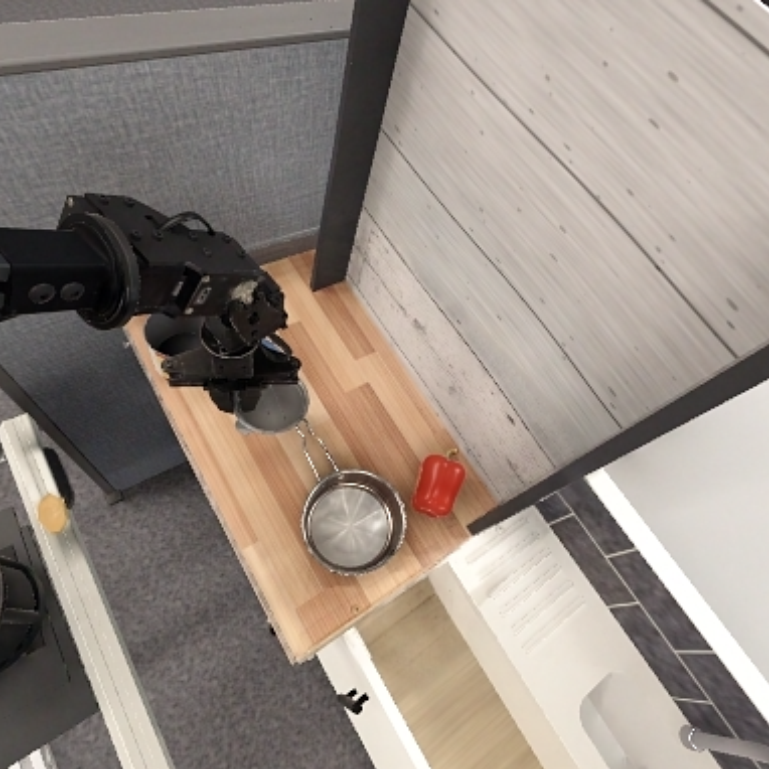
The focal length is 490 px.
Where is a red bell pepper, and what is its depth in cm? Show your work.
Pixel: (451, 474)
Edge pixels: (425, 515), (451, 449)
Apparent span = √((451 − 425)² + (515 − 449)²) = 71 px
Actual span ≈ 7.3 cm
Depth = focal length × actual span ÷ apparent span = 490 × 7.3 ÷ 71 = 50.4 cm
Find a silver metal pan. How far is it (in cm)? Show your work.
Pixel: (355, 514)
Edge pixels: (306, 498), (398, 493)
Apparent span = √((398 − 306)² + (498 − 493)²) = 92 px
Actual span ≈ 8.8 cm
Depth = focal length × actual span ÷ apparent span = 490 × 8.8 ÷ 92 = 46.9 cm
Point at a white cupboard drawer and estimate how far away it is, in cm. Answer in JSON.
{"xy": [357, 691], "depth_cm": 65.0}
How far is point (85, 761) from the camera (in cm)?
81.1
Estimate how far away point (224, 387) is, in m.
0.37
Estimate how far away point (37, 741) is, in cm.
35.5
